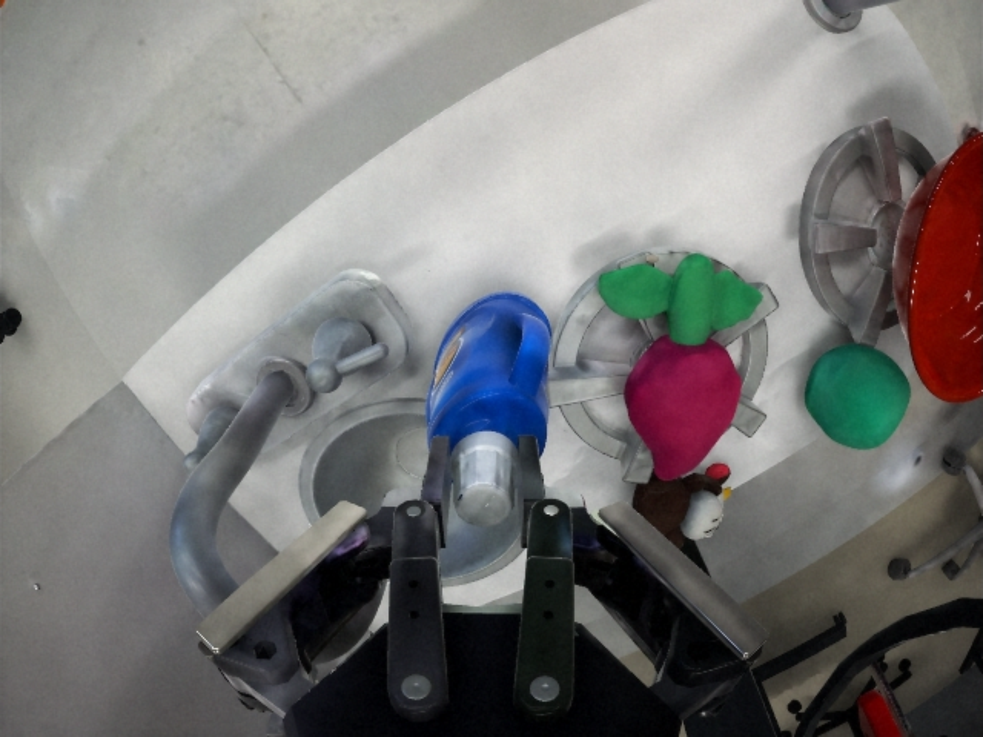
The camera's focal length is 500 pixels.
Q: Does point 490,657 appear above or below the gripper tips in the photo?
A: below
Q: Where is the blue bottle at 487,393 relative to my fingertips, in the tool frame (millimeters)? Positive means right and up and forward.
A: (+1, +24, +6)
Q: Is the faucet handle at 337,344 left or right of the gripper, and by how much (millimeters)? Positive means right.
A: -69
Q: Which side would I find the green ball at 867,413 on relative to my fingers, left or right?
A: right
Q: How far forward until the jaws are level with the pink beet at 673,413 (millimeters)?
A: 43
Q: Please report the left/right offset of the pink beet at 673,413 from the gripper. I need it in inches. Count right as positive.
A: +3.5
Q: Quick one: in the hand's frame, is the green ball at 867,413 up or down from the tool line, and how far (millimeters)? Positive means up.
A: -18
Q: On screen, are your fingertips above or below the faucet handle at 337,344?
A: below
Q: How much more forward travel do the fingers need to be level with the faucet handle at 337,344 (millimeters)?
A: 57
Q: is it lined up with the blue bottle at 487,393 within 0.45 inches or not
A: no
